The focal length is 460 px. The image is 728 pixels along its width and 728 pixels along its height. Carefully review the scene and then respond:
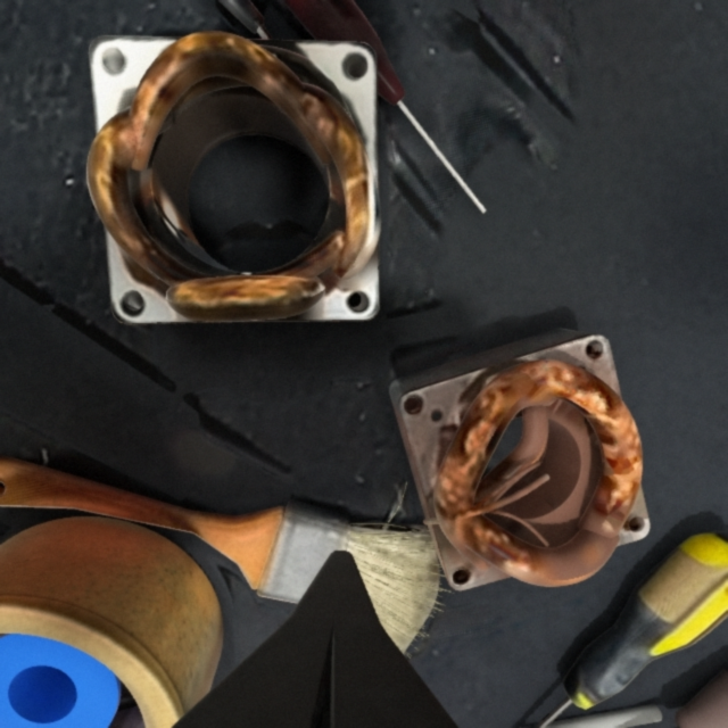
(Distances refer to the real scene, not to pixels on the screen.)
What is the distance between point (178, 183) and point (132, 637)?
14.6cm

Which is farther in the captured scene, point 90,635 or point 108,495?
point 108,495

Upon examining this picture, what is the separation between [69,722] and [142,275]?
15.8 cm

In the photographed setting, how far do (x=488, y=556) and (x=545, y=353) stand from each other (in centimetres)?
6.9

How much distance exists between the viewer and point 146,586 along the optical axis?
0.161 meters

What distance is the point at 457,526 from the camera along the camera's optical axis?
0.147m

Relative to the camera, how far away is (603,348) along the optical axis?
15.8 centimetres

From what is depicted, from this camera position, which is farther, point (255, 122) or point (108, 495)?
point (108, 495)

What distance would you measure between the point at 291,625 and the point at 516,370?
10.3cm

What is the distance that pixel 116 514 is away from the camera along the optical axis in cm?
17.6

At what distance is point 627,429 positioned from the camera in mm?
143

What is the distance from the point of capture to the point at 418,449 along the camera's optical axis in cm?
15.8

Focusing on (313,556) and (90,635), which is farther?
(313,556)

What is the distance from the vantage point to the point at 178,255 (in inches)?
5.42

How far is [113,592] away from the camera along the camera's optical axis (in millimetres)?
151

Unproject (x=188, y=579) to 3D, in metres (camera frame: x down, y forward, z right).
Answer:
(0.084, 0.181, -0.069)

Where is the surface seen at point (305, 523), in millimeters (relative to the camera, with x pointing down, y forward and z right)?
(62, 179, -23)
